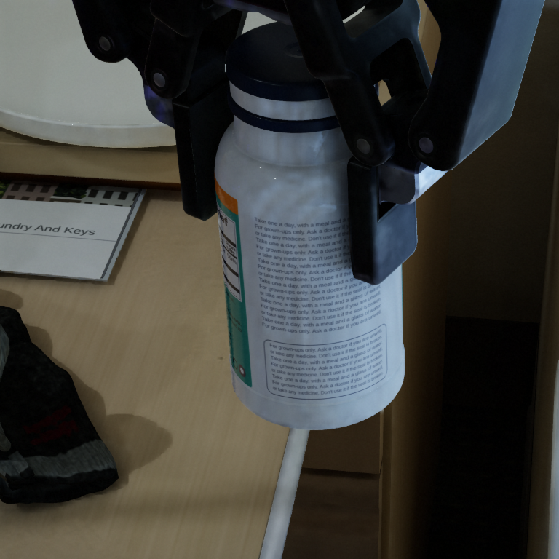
**Question:** In three-dimensional space, how far apart are point (528, 347) and point (413, 493)?
**Answer:** around 58.6 cm

**Question:** Is it the case that the white printed paper at (68, 212) is closer to the camera than point (413, 493)? Write 1 for yes and 0 for no.
**Answer:** 1

**Question:** is point (78, 472) behind point (312, 399) depth-wise
Write 1 for yes and 0 for no.
**Answer:** 1

**Question:** From where this photo was taken, how far away is point (446, 327)?
**Answer:** around 181.0 cm

**Question:** Quick one: point (528, 347) nearer the lens than point (213, 324)? Write 1 for yes and 0 for no.
**Answer:** 0

**Question:** Give the 3D distance separating point (213, 324) and the white printed paper at (68, 212).
**Answer:** around 12.7 cm

**Question:** Is point (368, 151) more distant from the camera than 70 cm? Write 1 for yes and 0 for no.
**Answer:** 0

